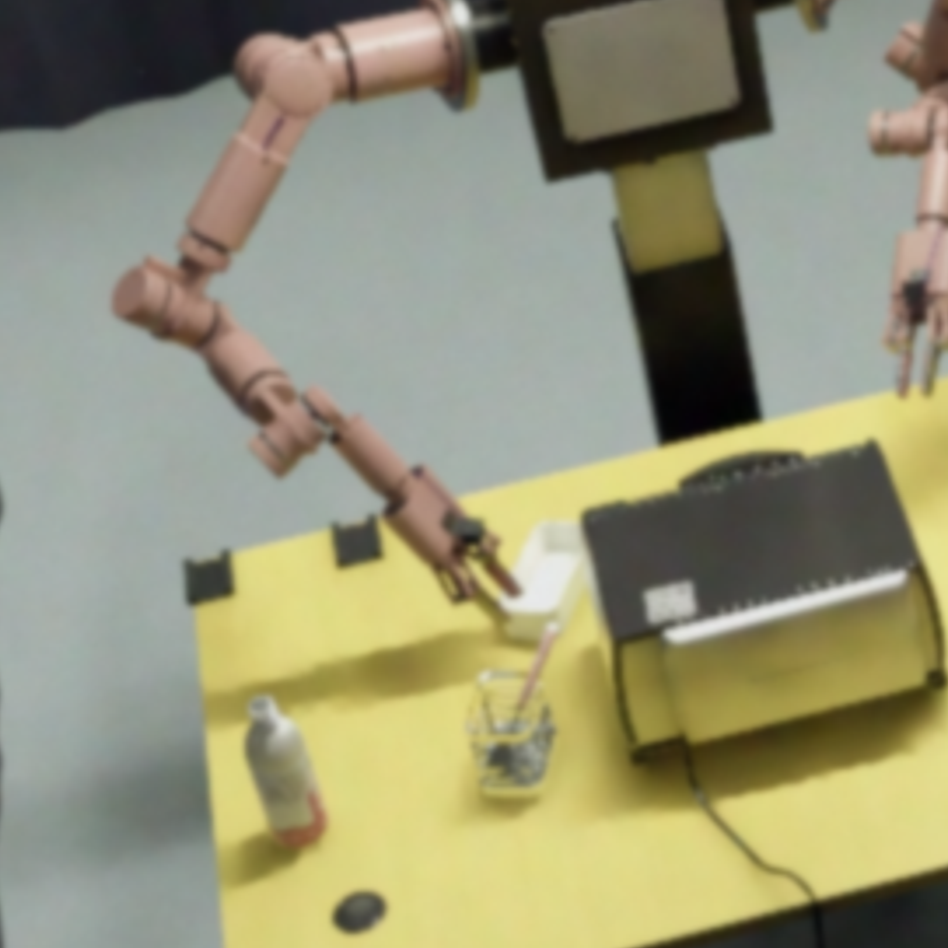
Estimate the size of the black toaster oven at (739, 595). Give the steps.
Real size ≈ 36.0 cm
Edges: (598, 631), (919, 551)
Size in pixels = √((919 - 598)² + (631 - 551)²) = 331 px
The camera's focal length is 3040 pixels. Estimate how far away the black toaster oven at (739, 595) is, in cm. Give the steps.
Depth = focal length × real size / size in pixels = 3040 × 36.0 / 331 = 330.6 cm
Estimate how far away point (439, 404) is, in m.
5.189
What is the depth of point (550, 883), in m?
3.265
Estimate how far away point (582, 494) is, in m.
3.784
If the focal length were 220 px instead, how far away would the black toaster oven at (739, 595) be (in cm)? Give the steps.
Depth = focal length × real size / size in pixels = 220 × 36.0 / 331 = 23.9 cm
